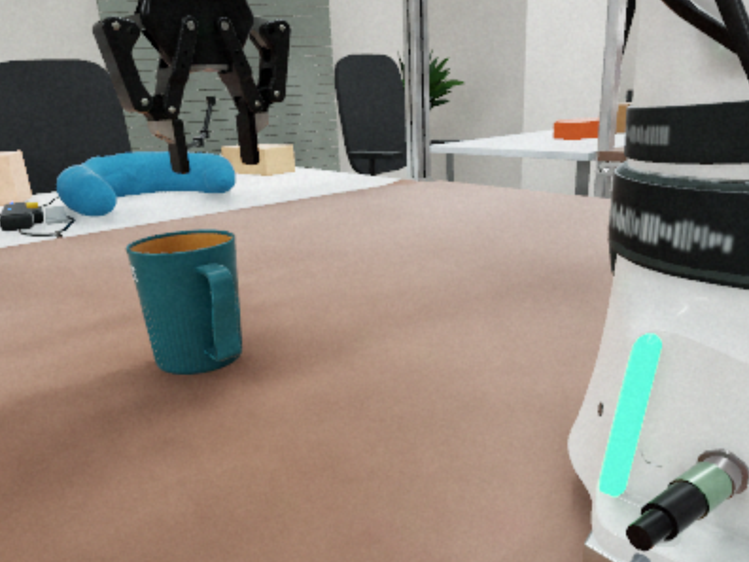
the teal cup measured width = 72 millimeters
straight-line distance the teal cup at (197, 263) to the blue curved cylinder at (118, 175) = 1112 millimeters
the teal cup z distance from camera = 440 millimeters
